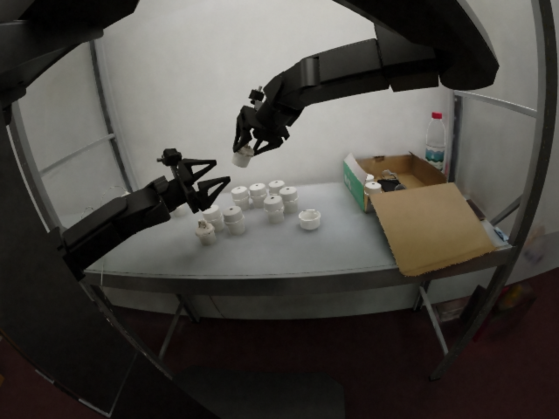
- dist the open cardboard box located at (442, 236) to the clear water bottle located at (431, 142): 0.33m
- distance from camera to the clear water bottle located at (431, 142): 0.63m
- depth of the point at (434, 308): 1.05m
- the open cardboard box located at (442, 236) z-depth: 0.44m
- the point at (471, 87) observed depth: 0.27m
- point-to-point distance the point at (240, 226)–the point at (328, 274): 0.25m
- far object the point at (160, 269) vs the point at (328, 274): The point at (160, 269)
